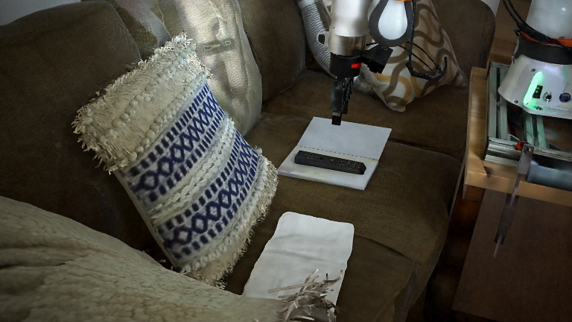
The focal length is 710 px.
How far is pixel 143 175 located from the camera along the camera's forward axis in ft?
4.209

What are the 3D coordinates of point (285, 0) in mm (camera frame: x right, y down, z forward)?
(-1, -499, 2210)

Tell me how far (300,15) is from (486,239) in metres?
1.019

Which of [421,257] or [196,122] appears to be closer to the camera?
[196,122]

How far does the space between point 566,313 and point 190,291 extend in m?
1.616

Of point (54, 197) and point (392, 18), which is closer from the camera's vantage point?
point (54, 197)

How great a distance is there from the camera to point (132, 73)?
1377mm

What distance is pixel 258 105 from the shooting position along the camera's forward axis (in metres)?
2.008

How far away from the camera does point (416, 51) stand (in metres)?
2.200

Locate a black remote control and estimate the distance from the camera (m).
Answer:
(306, 157), 1.806 m

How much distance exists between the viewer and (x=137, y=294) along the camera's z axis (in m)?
0.893

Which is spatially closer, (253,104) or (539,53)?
(539,53)

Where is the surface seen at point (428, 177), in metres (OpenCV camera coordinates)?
(0.362, 0.043, 1.805)

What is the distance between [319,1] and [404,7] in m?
0.811

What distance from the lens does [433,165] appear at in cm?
187.8

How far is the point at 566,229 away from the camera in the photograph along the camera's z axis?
2627mm

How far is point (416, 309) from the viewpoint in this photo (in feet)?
6.956

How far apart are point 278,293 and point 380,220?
39.6cm

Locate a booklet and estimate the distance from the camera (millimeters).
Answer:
[360, 144], 1907 millimeters
